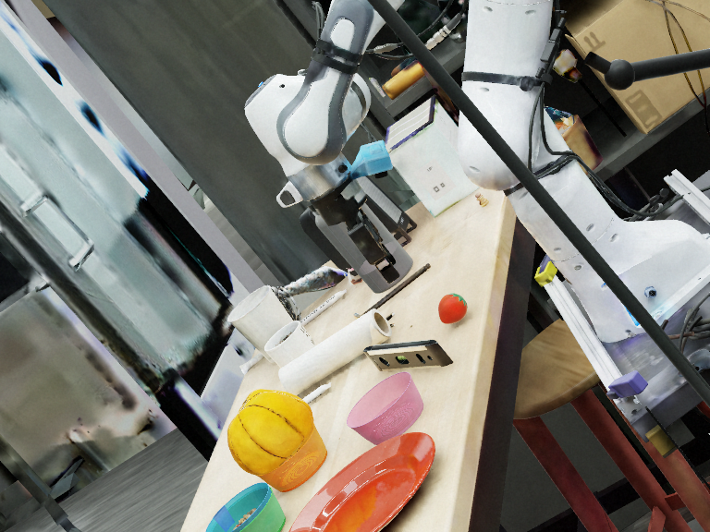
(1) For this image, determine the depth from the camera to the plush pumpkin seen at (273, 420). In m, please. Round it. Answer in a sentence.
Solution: The distance from the camera to the plush pumpkin seen at (273, 420) comes out to 2.6 metres.
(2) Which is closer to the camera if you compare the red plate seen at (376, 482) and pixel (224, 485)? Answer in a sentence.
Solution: Between pixel (224, 485) and the red plate seen at (376, 482), the nearer to the camera turns out to be the red plate seen at (376, 482).
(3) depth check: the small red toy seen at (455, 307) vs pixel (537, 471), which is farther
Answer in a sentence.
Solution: In this photo, of the small red toy seen at (455, 307) and pixel (537, 471), the more distant one is pixel (537, 471).
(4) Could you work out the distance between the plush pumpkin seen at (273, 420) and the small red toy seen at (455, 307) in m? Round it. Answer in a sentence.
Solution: distance from the plush pumpkin seen at (273, 420) to the small red toy seen at (455, 307) is roughly 0.4 metres
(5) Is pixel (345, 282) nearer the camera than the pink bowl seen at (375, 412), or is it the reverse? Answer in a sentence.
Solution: Pixel (345, 282) and the pink bowl seen at (375, 412) differ in depth, and the closer of them is the pink bowl seen at (375, 412).
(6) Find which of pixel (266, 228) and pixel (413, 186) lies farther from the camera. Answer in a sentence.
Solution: Depth comparison of pixel (266, 228) and pixel (413, 186): the farther is pixel (266, 228).
